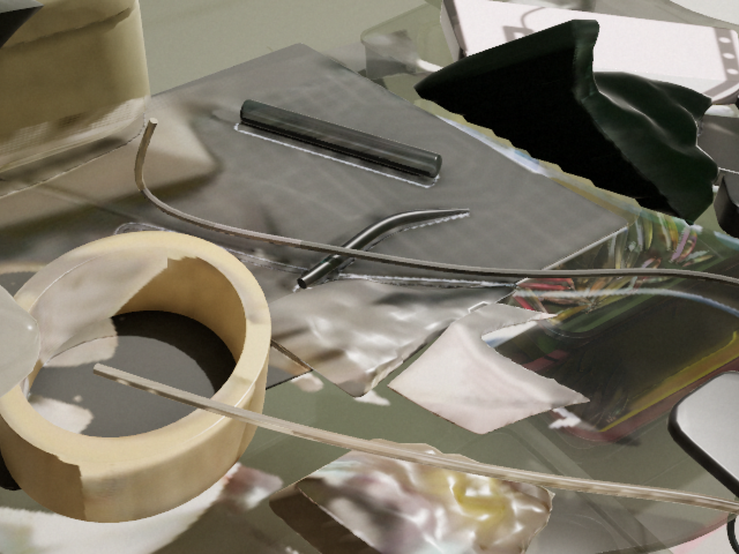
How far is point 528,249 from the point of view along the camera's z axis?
15.33 inches

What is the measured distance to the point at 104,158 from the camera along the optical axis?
420 millimetres

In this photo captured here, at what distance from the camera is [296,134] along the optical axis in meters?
0.433

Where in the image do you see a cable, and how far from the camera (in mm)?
[710, 278], 370 mm

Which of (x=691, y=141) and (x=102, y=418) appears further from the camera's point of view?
(x=691, y=141)

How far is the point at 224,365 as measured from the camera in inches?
13.19

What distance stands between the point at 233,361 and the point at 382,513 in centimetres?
9.1

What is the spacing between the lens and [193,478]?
0.286m

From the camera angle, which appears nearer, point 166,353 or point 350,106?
point 166,353

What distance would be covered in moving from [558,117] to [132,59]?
187 millimetres

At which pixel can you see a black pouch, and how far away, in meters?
(525, 80), 0.430 meters

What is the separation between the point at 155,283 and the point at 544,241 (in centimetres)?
15.7

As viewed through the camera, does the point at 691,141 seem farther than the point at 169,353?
Yes

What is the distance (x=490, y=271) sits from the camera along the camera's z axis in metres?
0.368

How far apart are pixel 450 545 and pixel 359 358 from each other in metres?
0.086

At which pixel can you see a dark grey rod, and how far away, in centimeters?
(394, 152), 41.9 centimeters

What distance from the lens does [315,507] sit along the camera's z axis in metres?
0.276

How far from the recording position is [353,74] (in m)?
0.483

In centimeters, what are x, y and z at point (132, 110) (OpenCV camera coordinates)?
(-10.4, -7.3, 42.2)

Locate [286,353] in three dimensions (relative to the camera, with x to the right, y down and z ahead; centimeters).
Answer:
(-2.9, 2.7, 34.1)

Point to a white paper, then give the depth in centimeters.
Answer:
[457,383], 32.9 centimeters
